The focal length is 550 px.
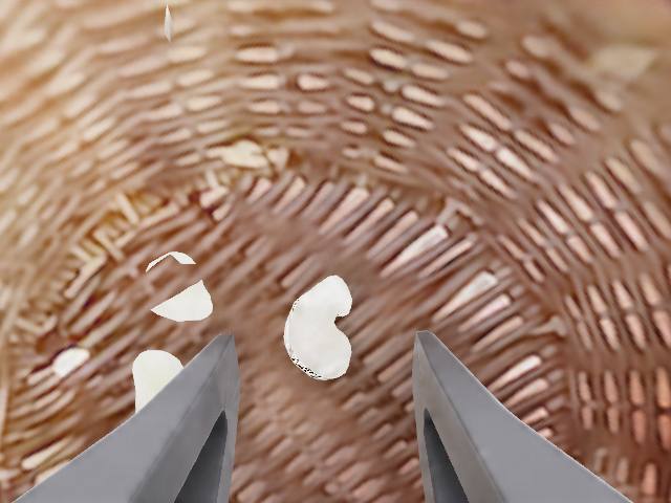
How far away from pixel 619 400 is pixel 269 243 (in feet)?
0.29

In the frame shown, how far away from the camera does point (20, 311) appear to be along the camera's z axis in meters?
0.13

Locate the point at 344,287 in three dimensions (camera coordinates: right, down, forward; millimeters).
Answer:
(2, 8, 126)

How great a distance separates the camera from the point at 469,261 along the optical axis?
0.425 ft

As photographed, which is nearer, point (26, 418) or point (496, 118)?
point (496, 118)

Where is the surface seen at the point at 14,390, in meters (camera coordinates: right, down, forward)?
(-0.076, 0.033, 0.132)

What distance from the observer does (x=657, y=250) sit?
0.376 feet

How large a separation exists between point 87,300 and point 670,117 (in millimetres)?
126

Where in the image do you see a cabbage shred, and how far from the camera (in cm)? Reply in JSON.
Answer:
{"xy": [301, 332], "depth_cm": 12.8}

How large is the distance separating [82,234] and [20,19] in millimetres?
47

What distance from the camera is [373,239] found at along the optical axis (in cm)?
13.0

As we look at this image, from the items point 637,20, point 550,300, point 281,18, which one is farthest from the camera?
point 550,300

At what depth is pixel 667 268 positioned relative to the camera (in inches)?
4.54

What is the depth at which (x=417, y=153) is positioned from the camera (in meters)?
0.12

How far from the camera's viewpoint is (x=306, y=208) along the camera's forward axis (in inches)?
5.06

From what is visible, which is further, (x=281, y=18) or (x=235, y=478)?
(x=235, y=478)

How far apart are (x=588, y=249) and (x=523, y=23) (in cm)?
5.2

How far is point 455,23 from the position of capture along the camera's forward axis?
101 mm
